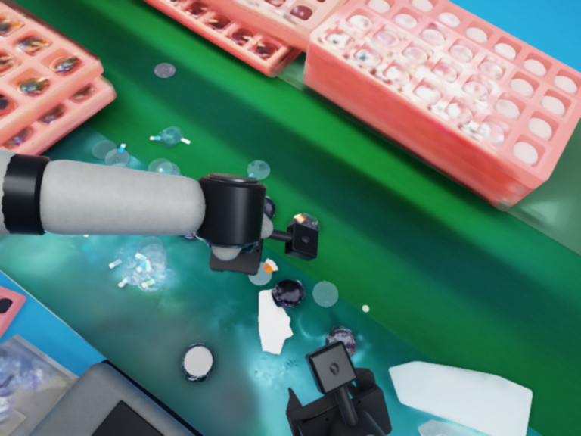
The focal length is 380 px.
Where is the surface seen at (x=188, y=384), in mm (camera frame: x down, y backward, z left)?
(244, -563, 149)

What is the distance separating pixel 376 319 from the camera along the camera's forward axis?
0.635m

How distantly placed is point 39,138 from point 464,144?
0.740 m

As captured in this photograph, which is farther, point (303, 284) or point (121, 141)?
point (121, 141)

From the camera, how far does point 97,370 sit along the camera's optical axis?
3.397ft

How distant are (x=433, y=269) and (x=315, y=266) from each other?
213 mm

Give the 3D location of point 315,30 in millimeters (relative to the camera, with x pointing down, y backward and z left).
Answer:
(-366, -752, -50)

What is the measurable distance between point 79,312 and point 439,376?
0.566 metres

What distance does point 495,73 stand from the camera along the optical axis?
762 millimetres

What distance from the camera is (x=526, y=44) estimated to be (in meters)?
0.800

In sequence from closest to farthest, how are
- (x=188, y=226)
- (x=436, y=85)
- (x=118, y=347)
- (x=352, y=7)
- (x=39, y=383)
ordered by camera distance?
(x=188, y=226)
(x=118, y=347)
(x=436, y=85)
(x=352, y=7)
(x=39, y=383)

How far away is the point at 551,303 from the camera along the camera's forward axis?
679 mm

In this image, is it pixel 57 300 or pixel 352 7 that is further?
pixel 352 7

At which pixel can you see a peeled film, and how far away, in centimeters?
(172, 136), 74.7 centimeters

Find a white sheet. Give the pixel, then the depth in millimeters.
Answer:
(502, 407), 591 millimeters

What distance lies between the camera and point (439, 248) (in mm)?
705

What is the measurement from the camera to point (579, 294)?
693mm

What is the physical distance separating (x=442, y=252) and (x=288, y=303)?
0.301m

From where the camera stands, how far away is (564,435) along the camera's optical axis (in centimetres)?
58.7

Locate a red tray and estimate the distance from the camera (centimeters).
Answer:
[495, 203], 74.7 centimeters
